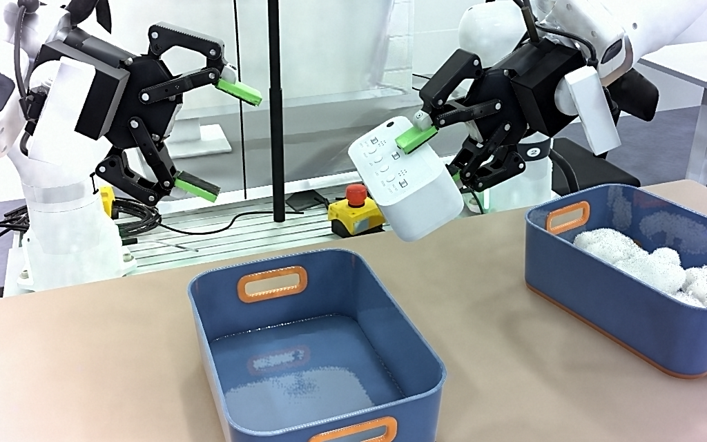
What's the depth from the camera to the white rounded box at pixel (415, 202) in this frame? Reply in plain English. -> Roughly 64.0 centimeters from the viewpoint.
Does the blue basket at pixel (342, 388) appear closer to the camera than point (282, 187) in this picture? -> Yes
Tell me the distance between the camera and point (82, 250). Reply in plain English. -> Around 116.3 centimeters.
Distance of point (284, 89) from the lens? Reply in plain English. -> The depth is 168.3 centimeters.
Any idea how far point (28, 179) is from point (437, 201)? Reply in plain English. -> Around 72.3 centimeters.
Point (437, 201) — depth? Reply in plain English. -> Its depth is about 64.5 centimeters.
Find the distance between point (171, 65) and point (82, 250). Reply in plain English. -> Estimated: 56.2 centimeters.
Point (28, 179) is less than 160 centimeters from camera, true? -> Yes
